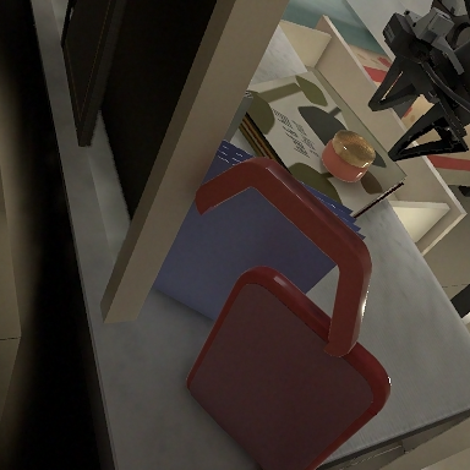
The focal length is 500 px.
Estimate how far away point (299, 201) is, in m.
0.243
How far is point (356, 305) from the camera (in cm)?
24.7
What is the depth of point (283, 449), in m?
0.336
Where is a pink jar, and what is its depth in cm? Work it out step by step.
Position in the image: (334, 168)
Endpoints: (323, 149), (359, 178)
Apparent size = √((359 − 323)² + (178 − 149)²) = 46 px
True size ≈ 5.6 cm
Distance = focal length × true size / apparent size = 500 × 5.6 / 46 = 60.9 cm
